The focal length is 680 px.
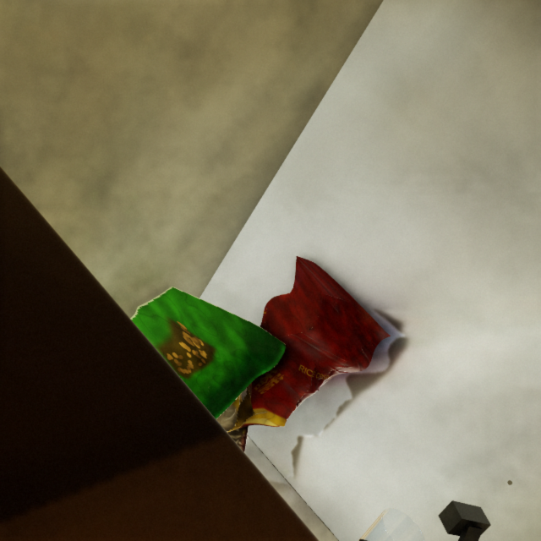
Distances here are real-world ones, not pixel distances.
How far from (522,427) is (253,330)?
1.159 feet

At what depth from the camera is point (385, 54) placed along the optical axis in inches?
33.75

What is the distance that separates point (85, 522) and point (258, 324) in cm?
68.4

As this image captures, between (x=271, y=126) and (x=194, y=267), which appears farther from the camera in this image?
(x=194, y=267)

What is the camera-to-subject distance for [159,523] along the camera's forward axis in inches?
13.00

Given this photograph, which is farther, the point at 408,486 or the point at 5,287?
the point at 408,486

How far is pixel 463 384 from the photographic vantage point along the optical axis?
0.82m

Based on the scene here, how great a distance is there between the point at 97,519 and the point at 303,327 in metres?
0.58

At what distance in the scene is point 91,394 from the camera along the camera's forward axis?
378 mm

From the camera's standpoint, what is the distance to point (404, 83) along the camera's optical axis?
84.4 cm

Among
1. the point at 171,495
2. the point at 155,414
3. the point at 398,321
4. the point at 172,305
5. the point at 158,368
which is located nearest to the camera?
the point at 171,495

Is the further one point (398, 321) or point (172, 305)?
point (172, 305)

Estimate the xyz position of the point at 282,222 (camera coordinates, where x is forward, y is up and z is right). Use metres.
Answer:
(0.956, 0.067, 0.017)

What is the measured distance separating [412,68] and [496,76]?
0.345ft

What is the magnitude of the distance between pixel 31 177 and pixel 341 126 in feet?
1.37

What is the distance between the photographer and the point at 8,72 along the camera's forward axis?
560 mm

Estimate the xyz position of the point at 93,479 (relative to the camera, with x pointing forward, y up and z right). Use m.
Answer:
(0.330, -0.102, -0.086)

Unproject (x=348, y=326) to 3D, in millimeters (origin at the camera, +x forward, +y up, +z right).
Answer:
(868, -72, 100)

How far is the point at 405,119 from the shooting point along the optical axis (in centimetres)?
84.6

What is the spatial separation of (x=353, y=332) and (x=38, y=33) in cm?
50.9

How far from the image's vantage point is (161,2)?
0.62 meters

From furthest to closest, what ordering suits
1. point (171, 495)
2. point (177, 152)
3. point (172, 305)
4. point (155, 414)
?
point (172, 305)
point (177, 152)
point (155, 414)
point (171, 495)

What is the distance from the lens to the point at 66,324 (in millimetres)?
416
